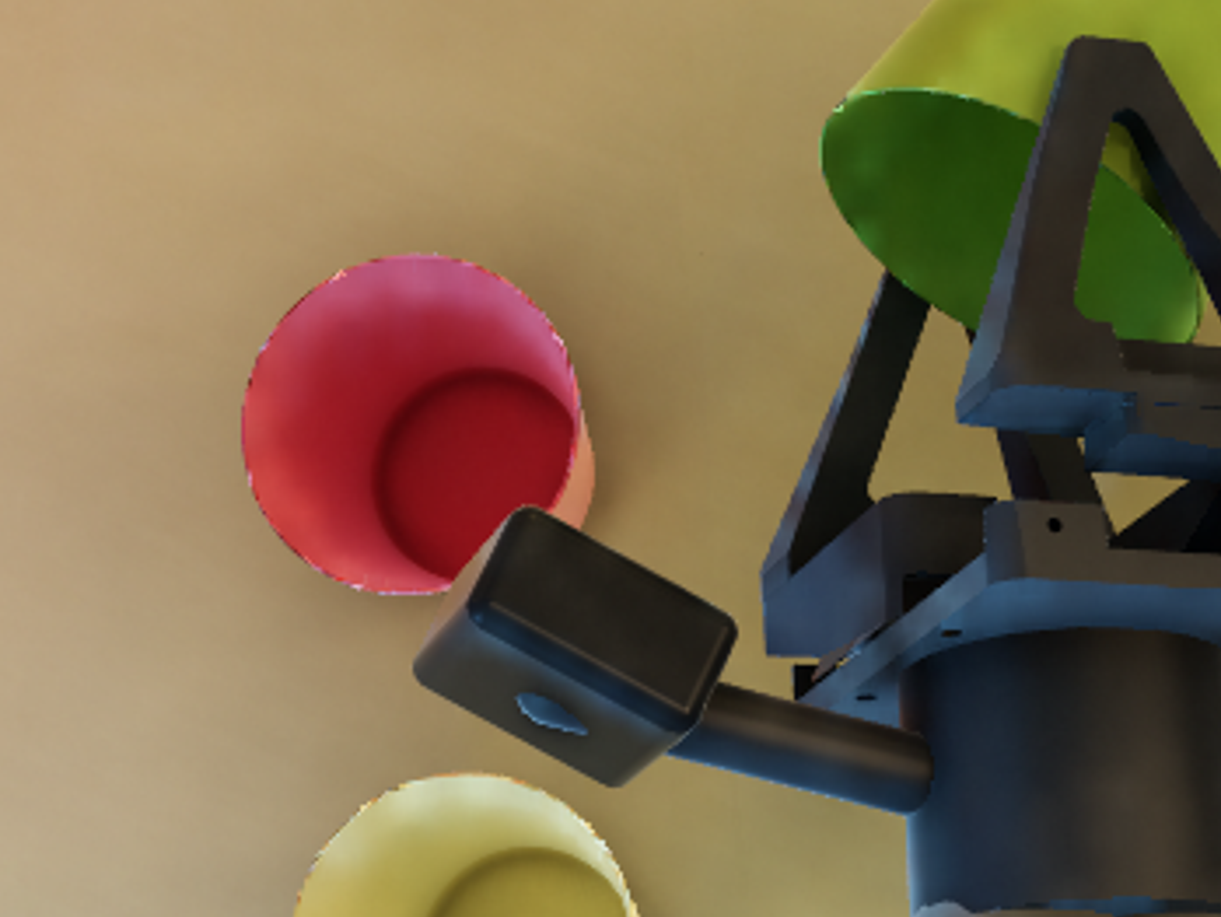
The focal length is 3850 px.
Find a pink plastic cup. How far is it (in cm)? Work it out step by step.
Pixel: (467, 390)
Edges: (255, 496), (566, 349)
Size in pixels = √((566 - 255)² + (496 - 349)²) = 344 px
True size ≈ 7.6 cm
Depth = focal length · true size / size in pixels = 3850 · 7.6 / 344 = 85.1 cm
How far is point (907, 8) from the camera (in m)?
0.933
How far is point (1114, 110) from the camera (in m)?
0.648
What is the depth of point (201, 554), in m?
0.930
